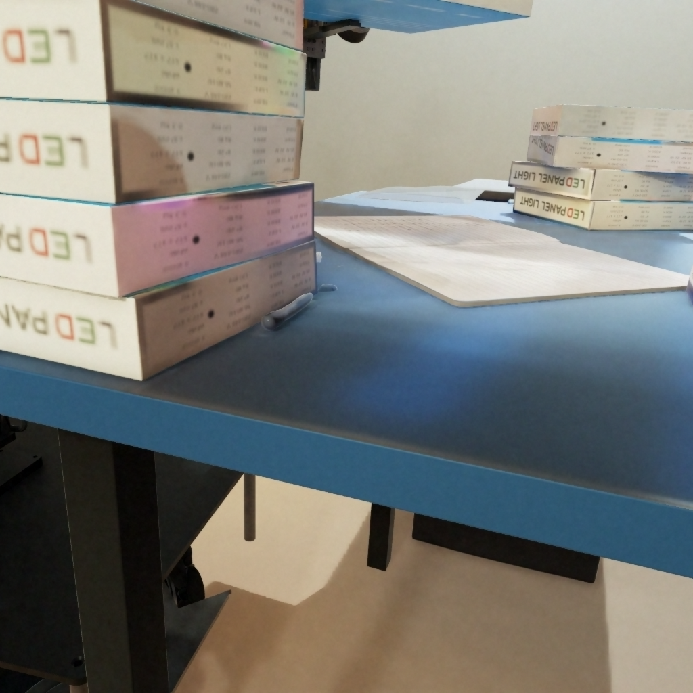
The point at (51, 525) is farther from the camera than the pen tube seen at (285, 311) by 459 mm.
The distance between the lens and the box seen at (214, 148) is 299 mm.
The vector from the point at (51, 525) to the point at (572, 555) has a length of 952 mm.
The open lined notebook seen at (524, 264) lies at roughly 536 mm from the camera.
The z-distance from the camera to the translucent plastic sheet seen at (415, 192) is 936 mm.
